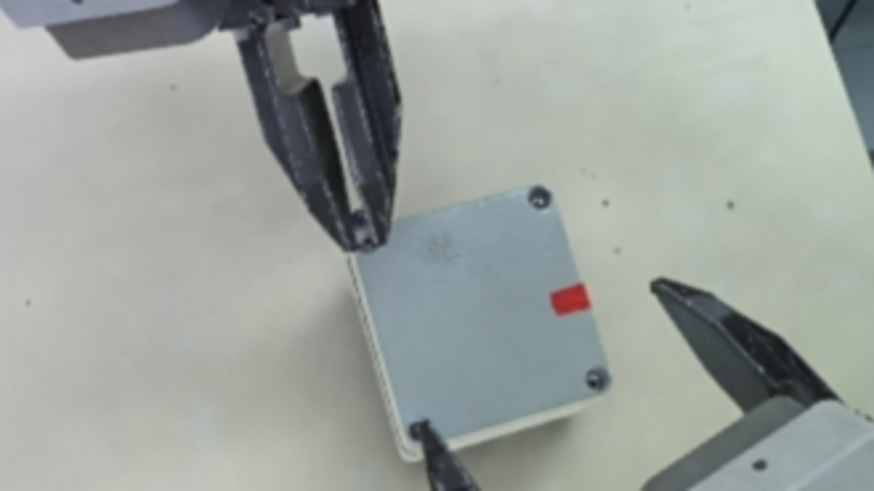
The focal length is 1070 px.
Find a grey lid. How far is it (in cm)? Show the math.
Location: (447, 335)
Edges: (449, 207), (511, 427)
Size in pixels = √((511 - 449)² + (427 - 207)²) = 229 px
Actual size ≈ 8.0 cm
Depth = focal length · actual size / size in pixels = 1070 · 8.0 / 229 = 37.4 cm
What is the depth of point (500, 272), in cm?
37.0
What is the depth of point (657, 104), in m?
0.459
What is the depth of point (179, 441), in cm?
40.2
